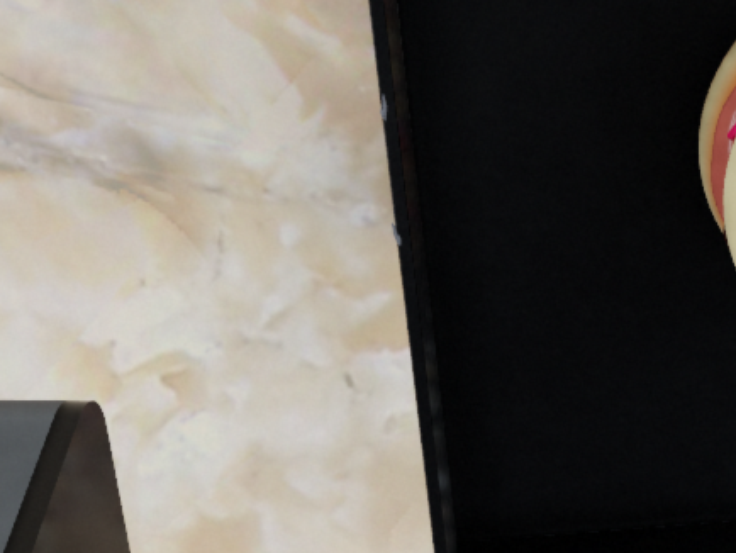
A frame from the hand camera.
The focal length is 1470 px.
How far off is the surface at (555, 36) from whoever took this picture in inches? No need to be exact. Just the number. 9
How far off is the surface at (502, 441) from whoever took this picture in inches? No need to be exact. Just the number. 10
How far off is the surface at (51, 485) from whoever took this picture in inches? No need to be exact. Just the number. 3
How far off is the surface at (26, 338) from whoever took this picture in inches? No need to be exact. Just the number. 17
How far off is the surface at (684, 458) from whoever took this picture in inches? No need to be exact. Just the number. 10
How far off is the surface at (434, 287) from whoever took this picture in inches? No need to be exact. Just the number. 10
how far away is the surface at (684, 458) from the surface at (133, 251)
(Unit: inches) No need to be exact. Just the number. 8
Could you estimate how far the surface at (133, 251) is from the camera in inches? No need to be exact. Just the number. 16
